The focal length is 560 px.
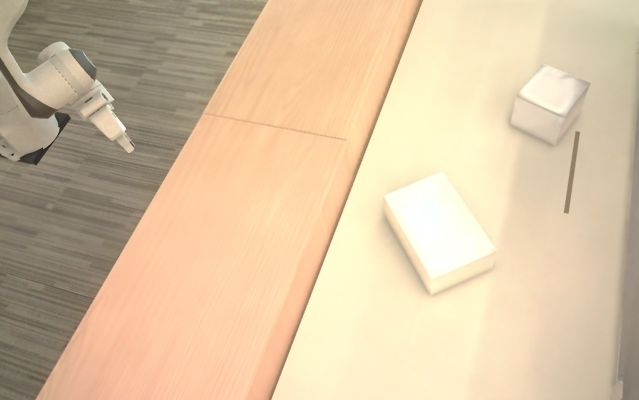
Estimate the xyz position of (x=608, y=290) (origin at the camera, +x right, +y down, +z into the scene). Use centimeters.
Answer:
(64.5, 20.3, 125.0)

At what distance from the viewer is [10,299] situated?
2.322 meters

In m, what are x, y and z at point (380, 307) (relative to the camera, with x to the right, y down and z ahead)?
(0.141, 0.250, 1.301)

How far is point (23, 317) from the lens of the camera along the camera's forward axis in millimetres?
2267

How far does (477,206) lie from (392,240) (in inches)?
9.22

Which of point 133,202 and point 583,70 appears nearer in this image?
point 583,70

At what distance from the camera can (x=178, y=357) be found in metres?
1.143

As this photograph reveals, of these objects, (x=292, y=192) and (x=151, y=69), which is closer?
(x=292, y=192)

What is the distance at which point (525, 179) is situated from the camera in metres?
1.440

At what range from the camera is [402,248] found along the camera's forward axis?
1.378 metres

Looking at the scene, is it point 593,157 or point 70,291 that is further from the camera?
point 70,291

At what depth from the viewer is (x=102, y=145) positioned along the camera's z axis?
274.2 cm

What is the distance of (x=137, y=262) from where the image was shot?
1282mm

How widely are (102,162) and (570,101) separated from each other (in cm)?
209.7

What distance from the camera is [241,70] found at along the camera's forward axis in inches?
62.66

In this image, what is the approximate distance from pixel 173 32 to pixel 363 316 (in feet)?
7.887

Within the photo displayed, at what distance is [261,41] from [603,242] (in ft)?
3.488
